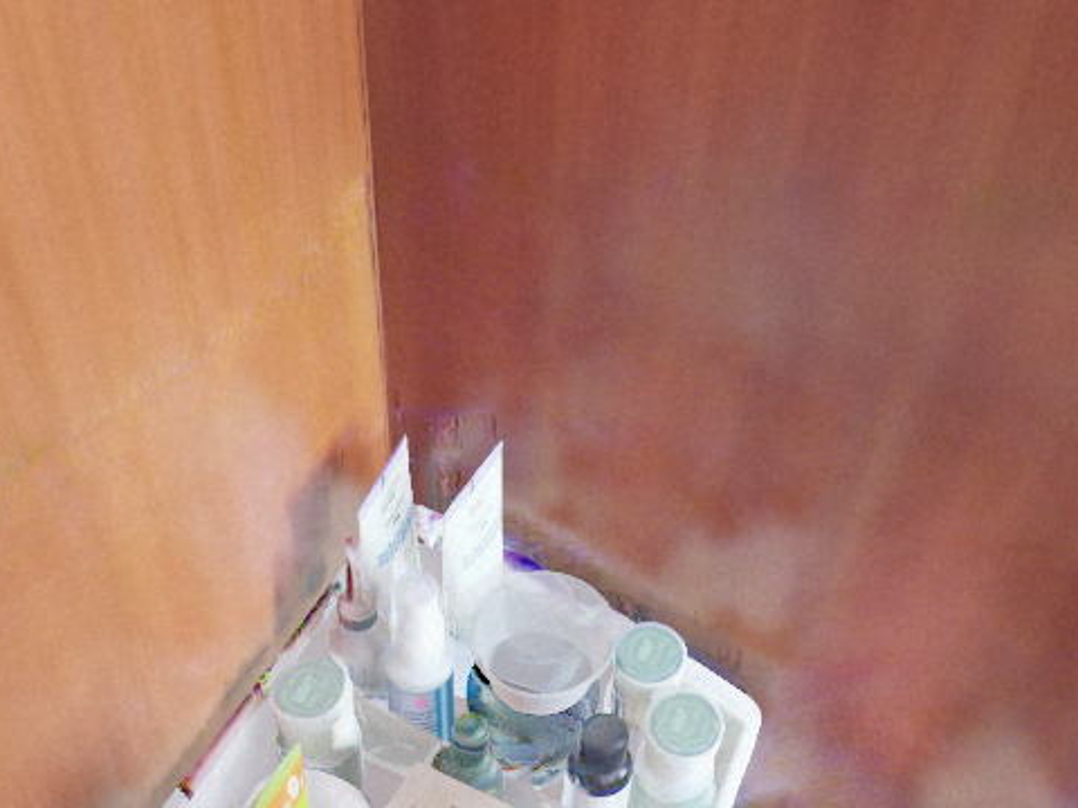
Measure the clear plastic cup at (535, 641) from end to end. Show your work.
Real size ≈ 6.1 cm
Edges: (491, 686), (590, 588)
Size in pixels = √((590 − 491)² + (686 − 588)²) = 139 px
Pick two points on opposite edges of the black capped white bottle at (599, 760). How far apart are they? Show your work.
Real size ≈ 2.6 cm
Edges: (568, 757), (632, 764)
Size in pixels = √((632 − 568)² + (764 − 757)²) = 64 px
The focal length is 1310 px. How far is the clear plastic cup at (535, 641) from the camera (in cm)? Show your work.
Depth = focal length × real size / size in pixels = 1310 × 6.1 / 139 = 57.5 cm
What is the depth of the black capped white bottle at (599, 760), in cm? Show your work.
Depth = focal length × real size / size in pixels = 1310 × 2.6 / 64 = 53.2 cm
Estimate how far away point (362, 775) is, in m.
0.56
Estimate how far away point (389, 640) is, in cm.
54.1
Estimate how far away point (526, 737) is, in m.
0.54
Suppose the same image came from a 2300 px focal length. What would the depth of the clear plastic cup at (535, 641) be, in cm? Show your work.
Depth = focal length × real size / size in pixels = 2300 × 6.1 / 139 = 100.9 cm
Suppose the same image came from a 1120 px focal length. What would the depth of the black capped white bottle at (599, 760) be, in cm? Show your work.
Depth = focal length × real size / size in pixels = 1120 × 2.6 / 64 = 45.5 cm
